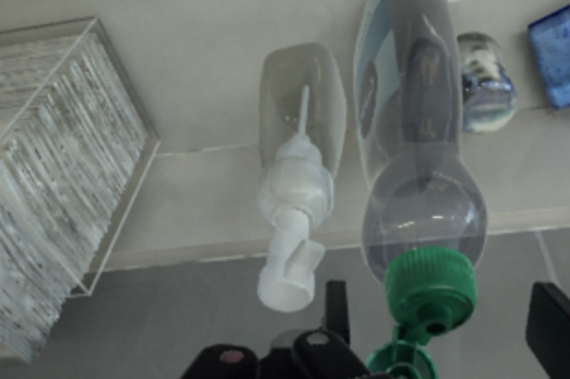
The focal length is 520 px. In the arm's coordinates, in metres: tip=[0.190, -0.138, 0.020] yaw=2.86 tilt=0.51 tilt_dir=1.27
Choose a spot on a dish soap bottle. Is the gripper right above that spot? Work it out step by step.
Dish soap bottle: at (424, 185)
Spot straight below the gripper: (431, 286)
Offset right in the image: about -0.001 m
Offset up in the image: about 0.014 m
Image right, in the arm's axes = (cos(yaw), sin(yaw)) = (cos(2.86), sin(2.86)) = (-0.961, 0.278)
Image up, in the arm's axes = (-sin(yaw), cos(yaw)) = (-0.278, -0.961)
Move = offset right * image right + offset up * image up = -0.001 * (-0.961, 0.278) + 0.014 * (-0.278, -0.961) = (-0.003, -0.014) m
New position = tip + move = (0.190, -0.138) + (-0.003, -0.014) = (0.187, -0.152) m
Length of the move = sqrt((-0.003)^2 + (-0.014)^2) = 0.014 m
Lined up (within 0.02 m)? 0.014 < 0.02, so yes
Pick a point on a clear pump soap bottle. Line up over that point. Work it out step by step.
Clear pump soap bottle: at (309, 126)
Spot straight below the gripper: (431, 286)
Offset right in the image: about -0.048 m
Offset up in the image: about -0.033 m (measured in the arm's xy plane; from this camera angle, the point appears above the landing spot)
Image right, in the arm's axes = (cos(yaw), sin(yaw)) = (cos(2.86), sin(2.86)) = (-0.961, 0.278)
Image up, in the arm's axes = (-sin(yaw), cos(yaw)) = (-0.278, -0.961)
Move = offset right * image right + offset up * image up = -0.048 * (-0.961, 0.278) + (-0.033) * (-0.278, -0.961) = (0.055, 0.018) m
New position = tip + move = (0.190, -0.138) + (0.055, 0.018) = (0.245, -0.120) m
Length of the move = sqrt(0.055^2 + 0.018^2) = 0.058 m
Lined up already (within 0.02 m)? 0.058 >= 0.02, so no
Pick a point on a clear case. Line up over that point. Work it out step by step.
Clear case: at (73, 169)
Spot straight below the gripper: (431, 286)
Offset right in the image: about -0.183 m
Offset up in the image: about -0.056 m (measured in the arm's xy plane; from this camera angle, the point appears above the landing spot)
Image right, in the arm's axes = (cos(yaw), sin(yaw)) = (cos(2.86), sin(2.86)) = (-0.961, 0.278)
Image up, in the arm's axes = (-sin(yaw), cos(yaw)) = (-0.278, -0.961)
Move = offset right * image right + offset up * image up = -0.183 * (-0.961, 0.278) + (-0.056) * (-0.278, -0.961) = (0.191, 0.003) m
New position = tip + move = (0.190, -0.138) + (0.191, 0.003) = (0.381, -0.135) m
Length of the move = sqrt(0.191^2 + 0.003^2) = 0.191 m
Lined up already (within 0.02 m)? 0.191 >= 0.02, so no
